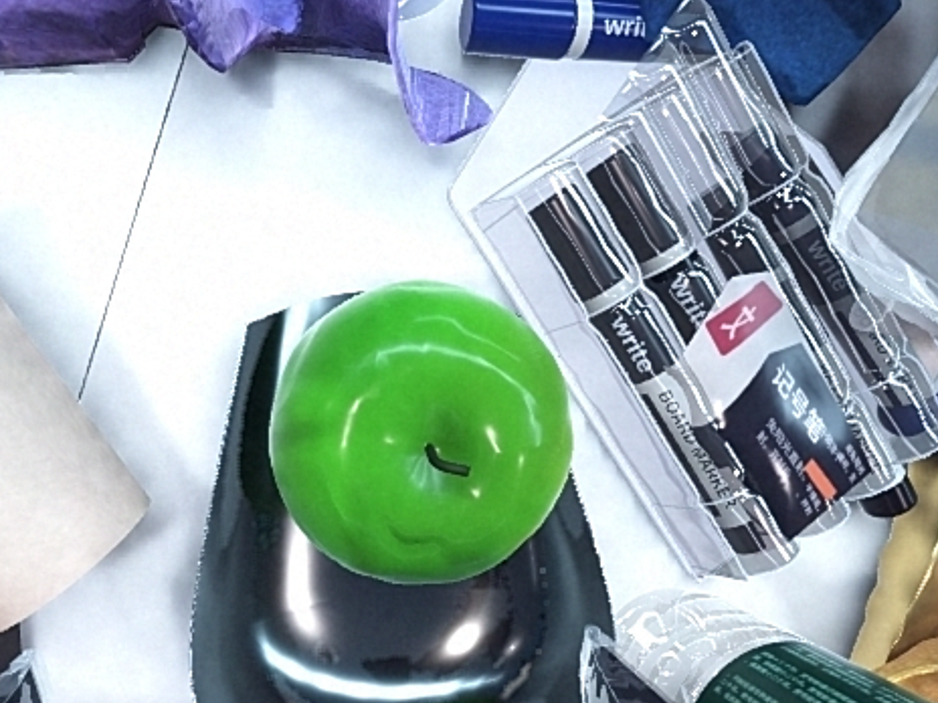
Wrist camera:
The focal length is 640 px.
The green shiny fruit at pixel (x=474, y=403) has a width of 7.6 centimetres.
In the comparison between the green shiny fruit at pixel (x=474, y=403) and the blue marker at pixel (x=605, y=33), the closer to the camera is the green shiny fruit.
